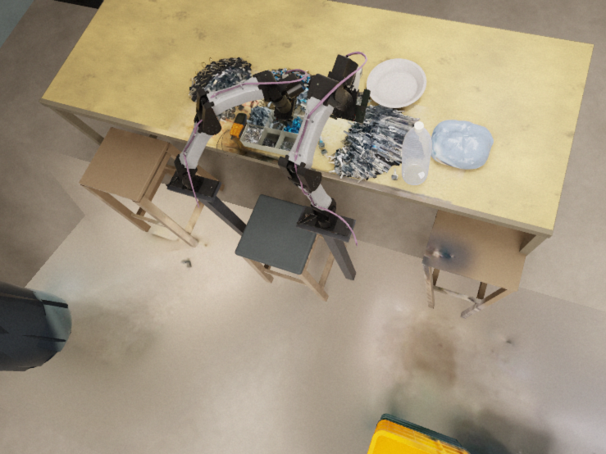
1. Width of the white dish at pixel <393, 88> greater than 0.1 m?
yes
